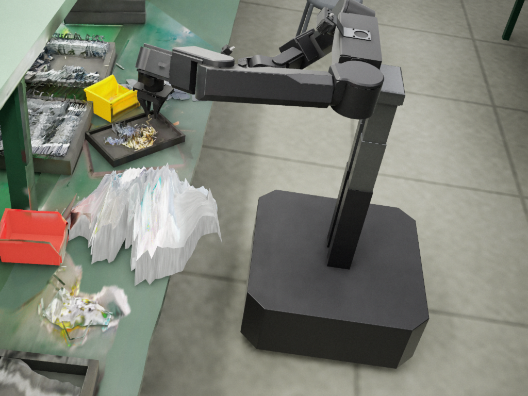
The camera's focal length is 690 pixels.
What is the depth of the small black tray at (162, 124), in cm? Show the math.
True size ≈ 24.4 cm
Edges: (96, 150), (174, 124)
Size in pixels = √((174 − 96)² + (150 − 124)²) = 82 px
Depth = focal length × true size ÷ size in pixels = 690 × 24.4 ÷ 82 = 205.3 cm
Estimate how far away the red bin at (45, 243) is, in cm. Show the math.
True size ≈ 12.2 cm
Edges: (32, 263), (35, 210)
Size in pixels = √((35 − 32)² + (263 − 210)²) = 53 px
Depth = focal length × true size ÷ size in pixels = 690 × 12.2 ÷ 53 = 158.8 cm
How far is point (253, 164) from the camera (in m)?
3.176
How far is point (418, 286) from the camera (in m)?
2.372
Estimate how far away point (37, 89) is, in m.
2.068
